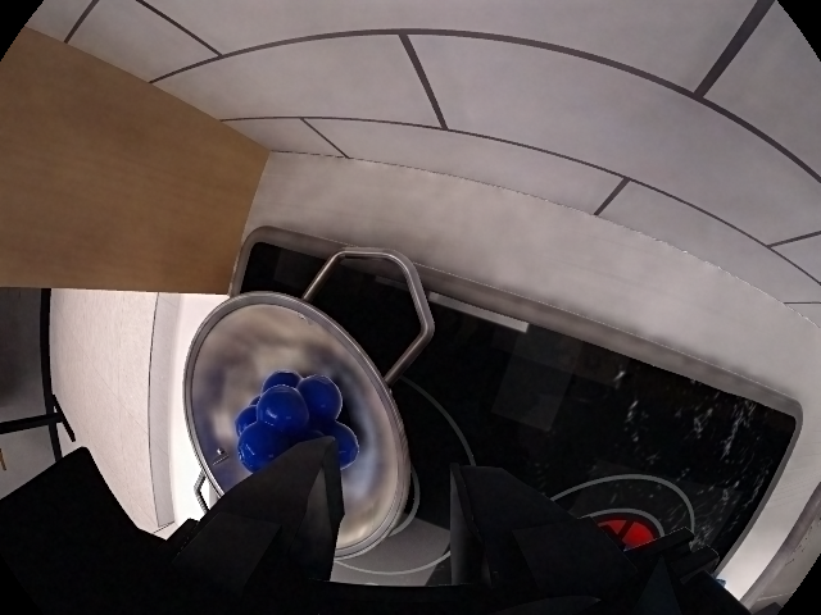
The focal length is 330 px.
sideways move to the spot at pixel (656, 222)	Right 7.9 centimetres.
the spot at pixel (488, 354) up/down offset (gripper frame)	Up 2.6 centimetres.
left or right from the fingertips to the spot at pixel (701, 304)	Right.
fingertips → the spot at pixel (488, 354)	5.2 centimetres.
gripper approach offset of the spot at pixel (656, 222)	1.0 centimetres.
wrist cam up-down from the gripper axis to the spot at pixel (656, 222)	Up 6.8 centimetres.
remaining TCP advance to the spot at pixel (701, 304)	1.6 centimetres.
